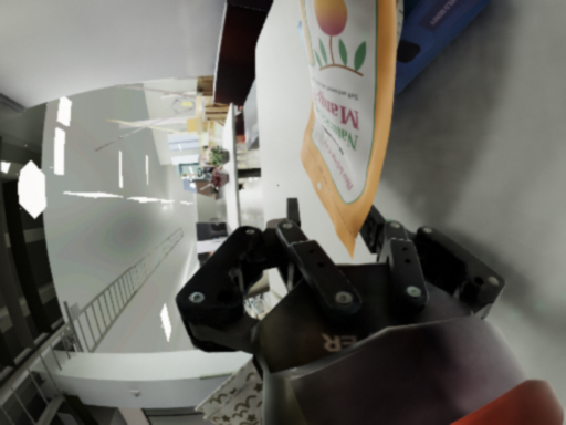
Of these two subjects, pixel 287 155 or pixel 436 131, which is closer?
pixel 436 131

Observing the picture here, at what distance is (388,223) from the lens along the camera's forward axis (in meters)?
0.127

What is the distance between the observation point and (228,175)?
1.607 m

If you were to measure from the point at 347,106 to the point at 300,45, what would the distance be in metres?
0.280

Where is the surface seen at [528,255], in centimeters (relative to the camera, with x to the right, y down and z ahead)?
(12.3, 2.1, 7.9)

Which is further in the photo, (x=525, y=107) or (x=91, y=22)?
(x=91, y=22)

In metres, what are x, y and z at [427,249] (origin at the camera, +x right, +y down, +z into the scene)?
(0.078, 0.020, 0.118)

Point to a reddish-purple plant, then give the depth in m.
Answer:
(218, 178), 1.570 m

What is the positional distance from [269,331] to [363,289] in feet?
0.124

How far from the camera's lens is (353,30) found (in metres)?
0.090

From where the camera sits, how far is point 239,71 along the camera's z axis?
5.407 feet

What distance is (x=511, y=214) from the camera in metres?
0.090

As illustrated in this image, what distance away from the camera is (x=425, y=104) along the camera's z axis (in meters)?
0.138

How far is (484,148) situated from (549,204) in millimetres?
48

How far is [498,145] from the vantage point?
93mm

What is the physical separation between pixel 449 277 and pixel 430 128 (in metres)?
0.095

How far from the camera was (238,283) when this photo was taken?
10.3 cm

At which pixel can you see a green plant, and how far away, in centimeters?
[219, 154], 143.7 centimeters

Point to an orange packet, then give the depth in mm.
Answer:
[338, 117], 134 mm

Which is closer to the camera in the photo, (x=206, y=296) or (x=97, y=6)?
(x=206, y=296)
